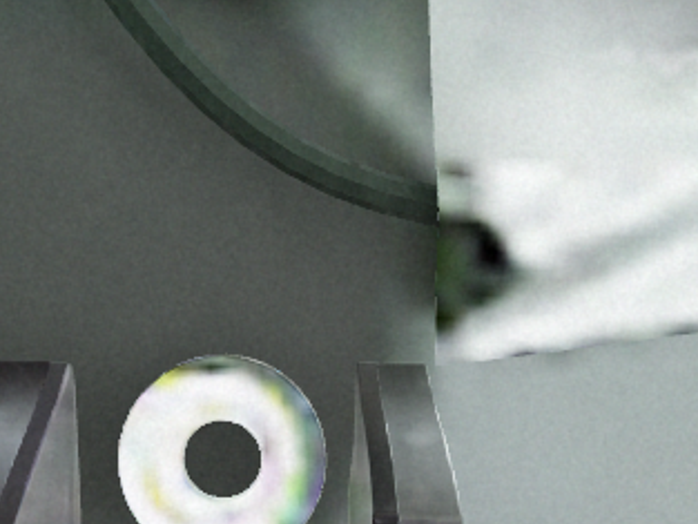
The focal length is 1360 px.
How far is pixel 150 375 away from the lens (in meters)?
0.150

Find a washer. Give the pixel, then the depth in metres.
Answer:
(291, 420), 0.148 metres

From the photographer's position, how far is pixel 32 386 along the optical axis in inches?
4.99

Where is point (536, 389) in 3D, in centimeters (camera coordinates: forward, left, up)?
(15.2, -2.1, -1.4)

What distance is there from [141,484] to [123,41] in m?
0.049

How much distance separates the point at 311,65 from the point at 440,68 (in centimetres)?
1.4

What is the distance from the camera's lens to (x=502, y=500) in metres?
0.152

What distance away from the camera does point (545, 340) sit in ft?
0.489

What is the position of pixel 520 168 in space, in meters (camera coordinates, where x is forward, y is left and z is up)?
(0.146, -0.018, 0.010)

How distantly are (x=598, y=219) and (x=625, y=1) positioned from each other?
0.025m

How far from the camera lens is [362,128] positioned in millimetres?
151

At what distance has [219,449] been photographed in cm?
15.0

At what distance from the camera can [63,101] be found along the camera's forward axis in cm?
14.9

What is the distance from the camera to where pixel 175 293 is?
0.150 m
